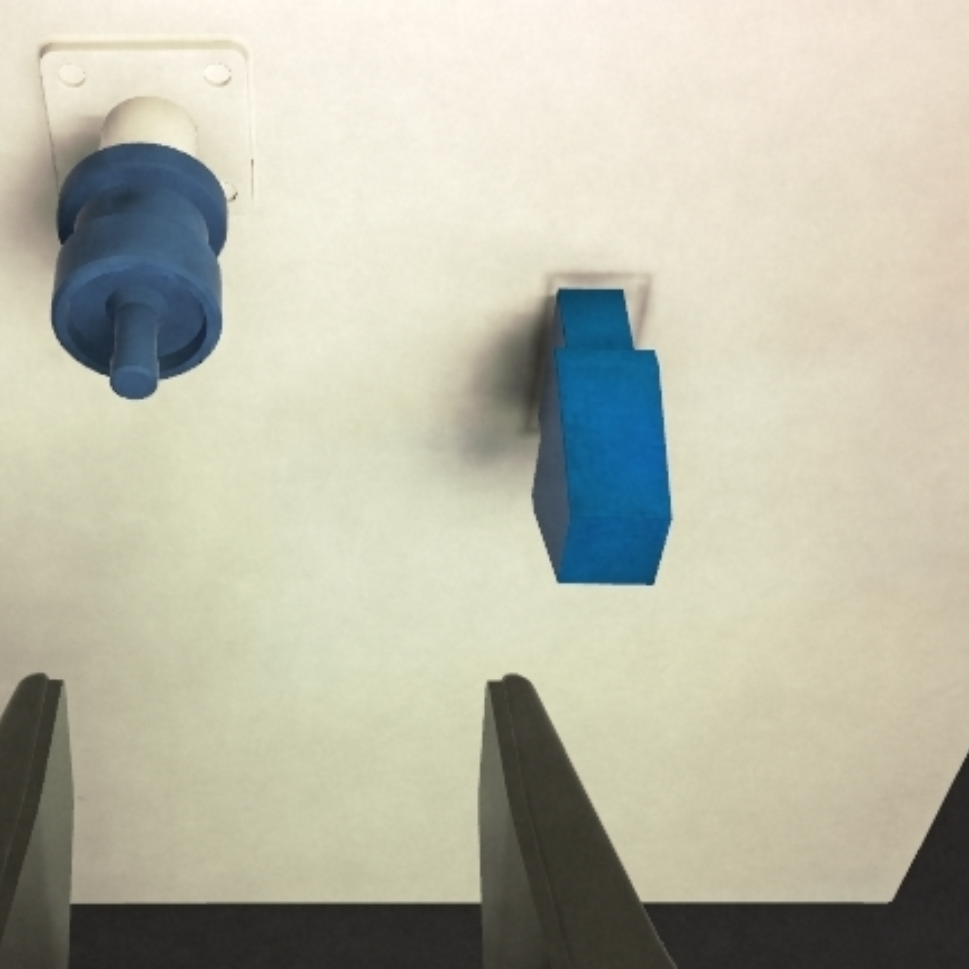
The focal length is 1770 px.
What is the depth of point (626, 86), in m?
0.152
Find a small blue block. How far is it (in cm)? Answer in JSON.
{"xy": [595, 398], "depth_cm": 15.9}
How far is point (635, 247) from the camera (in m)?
0.166
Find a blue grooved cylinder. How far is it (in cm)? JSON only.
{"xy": [120, 261], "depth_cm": 13.3}
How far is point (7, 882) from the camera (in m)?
0.103
